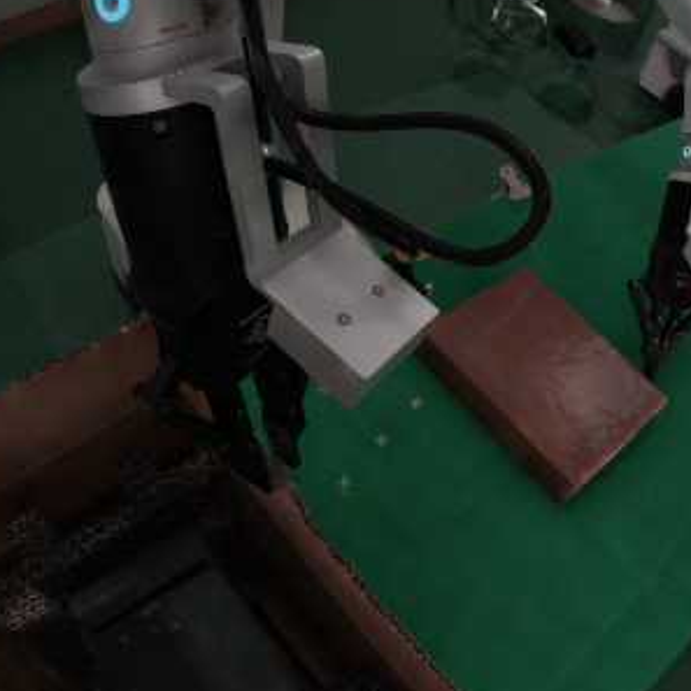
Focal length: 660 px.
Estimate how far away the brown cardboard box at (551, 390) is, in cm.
74.0
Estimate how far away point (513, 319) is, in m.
0.749
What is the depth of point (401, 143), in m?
2.171
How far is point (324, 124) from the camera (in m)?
0.203
